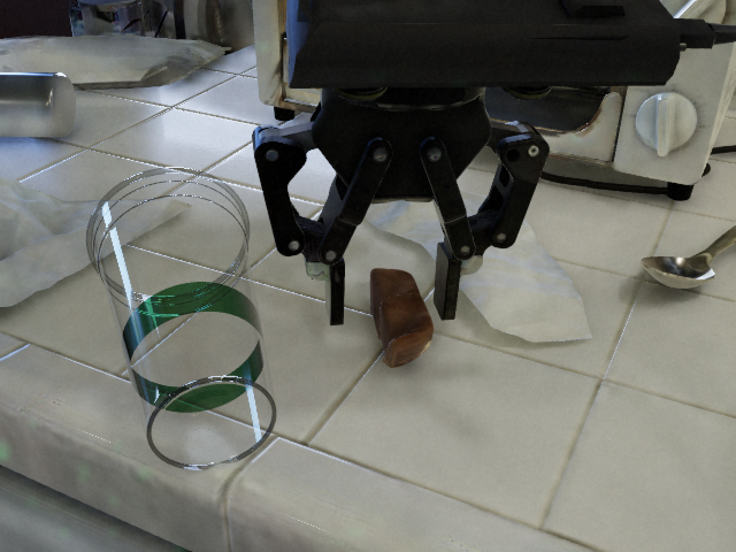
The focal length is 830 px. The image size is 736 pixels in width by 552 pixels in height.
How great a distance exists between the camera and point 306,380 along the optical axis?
1.399 ft

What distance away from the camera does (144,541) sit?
0.408 metres

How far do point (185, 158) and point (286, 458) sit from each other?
14.11 inches

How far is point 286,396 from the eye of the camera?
1.362 ft

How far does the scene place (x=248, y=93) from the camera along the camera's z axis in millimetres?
803

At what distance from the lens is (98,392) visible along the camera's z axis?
1.352 ft

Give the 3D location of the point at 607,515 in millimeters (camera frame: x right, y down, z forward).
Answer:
(101, 101, 351)

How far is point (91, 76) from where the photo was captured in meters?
0.799

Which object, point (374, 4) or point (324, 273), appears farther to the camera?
point (324, 273)

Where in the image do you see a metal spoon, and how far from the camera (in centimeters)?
(672, 269), 51.9 centimeters

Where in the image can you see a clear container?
(193, 265)

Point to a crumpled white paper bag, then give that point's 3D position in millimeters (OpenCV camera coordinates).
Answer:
[45, 52], at (-316, -219, 816)

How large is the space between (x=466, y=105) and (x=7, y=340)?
27.4cm

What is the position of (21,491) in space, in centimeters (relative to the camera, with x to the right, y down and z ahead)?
(-18.2, 11.3, 43.7)

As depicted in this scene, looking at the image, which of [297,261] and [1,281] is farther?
[297,261]

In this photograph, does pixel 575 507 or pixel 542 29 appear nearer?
pixel 542 29

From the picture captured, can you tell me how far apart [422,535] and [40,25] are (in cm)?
128.4

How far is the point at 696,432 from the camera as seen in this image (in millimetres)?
396

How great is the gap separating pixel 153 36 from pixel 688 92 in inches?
23.79

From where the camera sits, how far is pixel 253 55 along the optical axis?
911 millimetres
